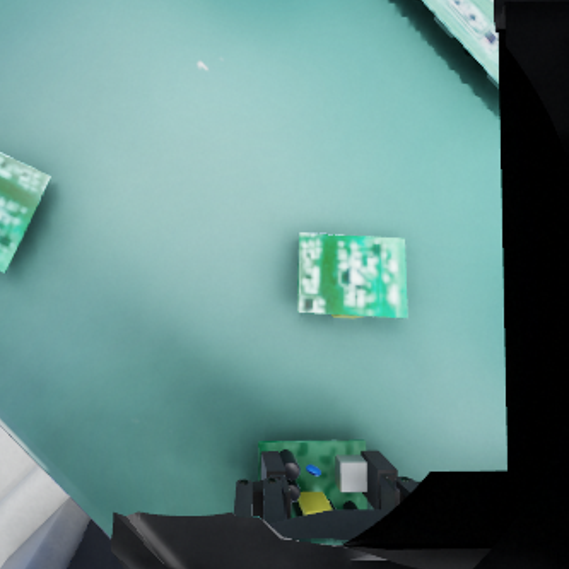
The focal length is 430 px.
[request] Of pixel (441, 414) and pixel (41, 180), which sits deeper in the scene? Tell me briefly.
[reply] Probably pixel (441, 414).
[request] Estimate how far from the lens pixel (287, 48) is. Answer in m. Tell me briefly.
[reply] The depth is 0.209 m.
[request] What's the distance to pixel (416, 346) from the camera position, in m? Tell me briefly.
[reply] 0.225 m, roughly.
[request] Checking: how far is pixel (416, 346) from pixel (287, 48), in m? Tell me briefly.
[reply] About 0.157 m.
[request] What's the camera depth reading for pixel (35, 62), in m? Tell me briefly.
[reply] Pixel (35, 62) sits about 0.186 m away.
